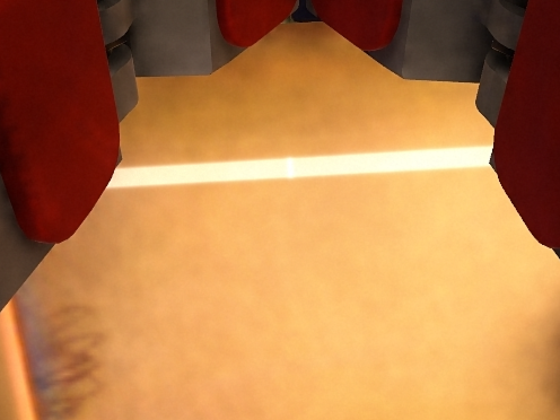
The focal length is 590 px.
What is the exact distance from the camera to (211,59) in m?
0.100

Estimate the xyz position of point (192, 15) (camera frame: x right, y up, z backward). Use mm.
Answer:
(-14, 31, -95)

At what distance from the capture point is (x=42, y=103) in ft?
0.186

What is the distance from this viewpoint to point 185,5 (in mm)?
94

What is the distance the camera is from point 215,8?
3.80 inches

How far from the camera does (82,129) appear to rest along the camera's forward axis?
0.215ft

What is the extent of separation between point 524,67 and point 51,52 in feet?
0.166

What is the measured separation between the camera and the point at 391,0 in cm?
9.4

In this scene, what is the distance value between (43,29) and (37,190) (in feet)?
0.050

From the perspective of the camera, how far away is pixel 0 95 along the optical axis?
50 mm

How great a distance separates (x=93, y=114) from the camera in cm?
6.7

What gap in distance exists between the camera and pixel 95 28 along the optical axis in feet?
0.215

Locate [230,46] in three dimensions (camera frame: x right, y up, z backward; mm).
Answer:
(-9, 29, -105)

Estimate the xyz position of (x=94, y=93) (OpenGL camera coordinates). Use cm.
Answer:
(-2.1, 1.3, -6.7)
